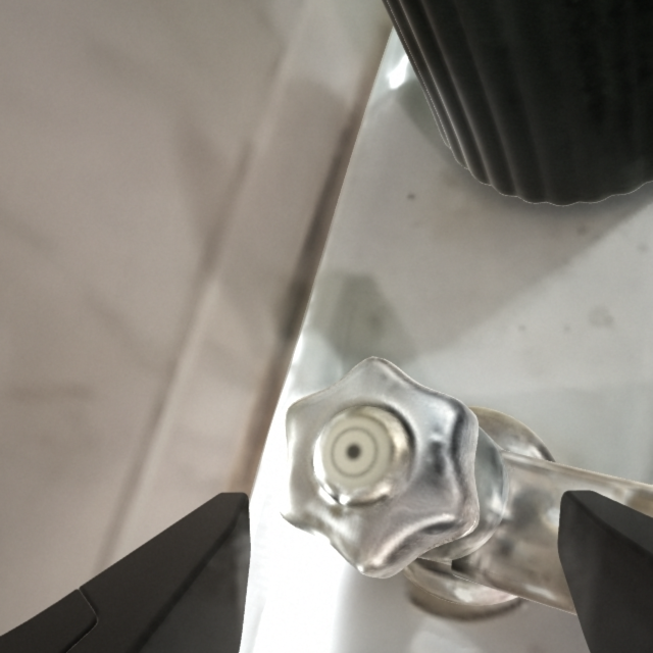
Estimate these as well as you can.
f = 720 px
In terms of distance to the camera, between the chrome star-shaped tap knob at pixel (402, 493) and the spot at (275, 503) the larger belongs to the spot at (275, 503).
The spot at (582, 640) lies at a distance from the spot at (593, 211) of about 4.0 in.
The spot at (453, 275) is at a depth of 7.7 in.
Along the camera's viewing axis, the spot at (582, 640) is 6.1 in out.
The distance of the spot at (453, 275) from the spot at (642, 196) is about 2.0 in.
